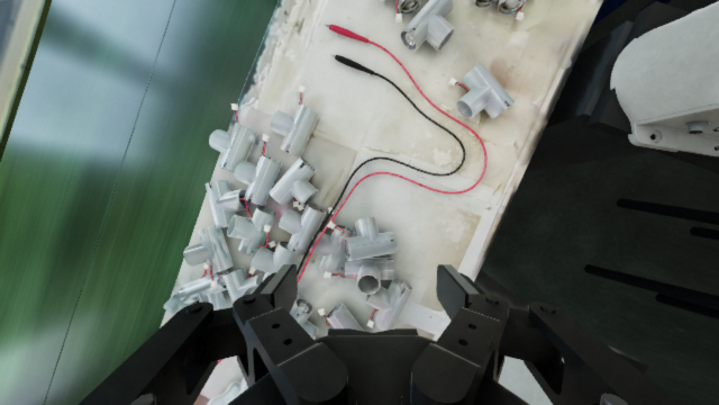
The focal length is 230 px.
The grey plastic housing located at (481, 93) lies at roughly 32.2 cm from the camera.
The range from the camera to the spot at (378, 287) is 32.9 cm.
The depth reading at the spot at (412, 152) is 36.5 cm.
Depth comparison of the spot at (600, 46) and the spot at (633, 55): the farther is the spot at (600, 46).
